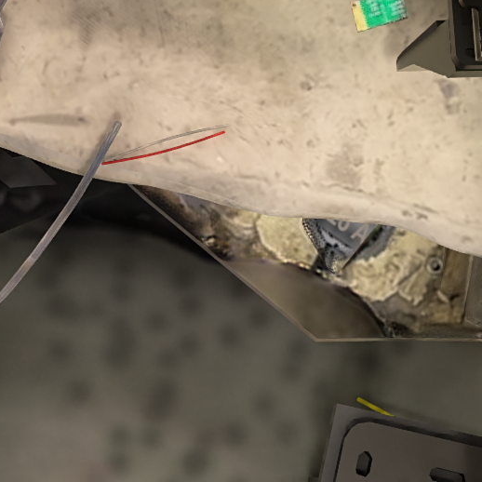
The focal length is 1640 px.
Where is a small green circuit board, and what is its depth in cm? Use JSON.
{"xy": [387, 11], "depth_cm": 73.2}
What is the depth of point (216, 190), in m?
0.73
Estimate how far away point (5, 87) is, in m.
0.72
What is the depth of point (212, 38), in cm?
73.1
